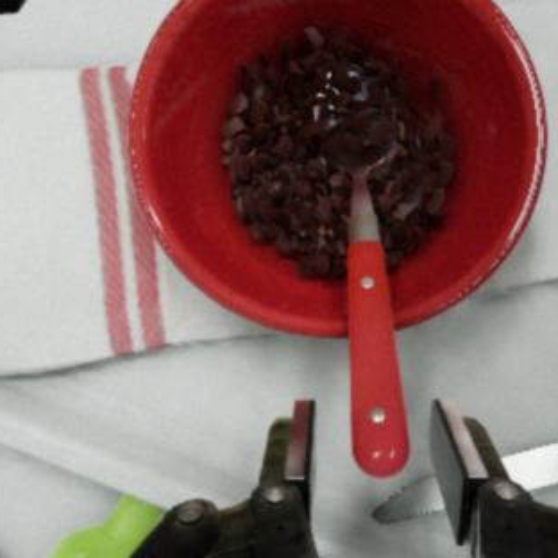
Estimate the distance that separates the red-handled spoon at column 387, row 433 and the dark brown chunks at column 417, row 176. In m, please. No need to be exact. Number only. 0.13
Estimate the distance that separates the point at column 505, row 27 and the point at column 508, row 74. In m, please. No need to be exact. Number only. 0.02
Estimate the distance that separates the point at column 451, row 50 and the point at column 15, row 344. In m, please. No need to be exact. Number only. 0.24
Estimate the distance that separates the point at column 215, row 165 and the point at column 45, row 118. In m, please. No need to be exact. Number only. 0.09
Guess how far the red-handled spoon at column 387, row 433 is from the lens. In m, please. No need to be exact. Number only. 0.14
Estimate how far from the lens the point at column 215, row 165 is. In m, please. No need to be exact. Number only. 0.24
